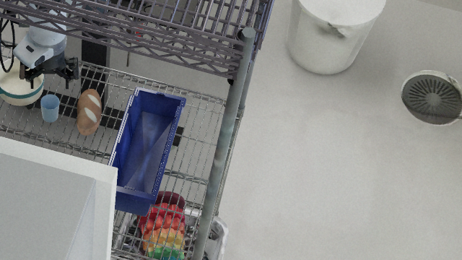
[request] Tell me how wide the light blue cup is. (Unit: metres) Digits only.
[reply] 0.05
[request] Please tell me how long the light blue cup is. (Unit: metres) Digits only.
[reply] 0.07
[request] How far off is the blue plastic bin at (155, 141) from the light blue cup at (46, 100)? (Unit: metres) Digits only.
[reply] 0.30
[request] Range to the blue plastic bin at (155, 141)? (Unit: metres) Digits only.
[reply] 2.81
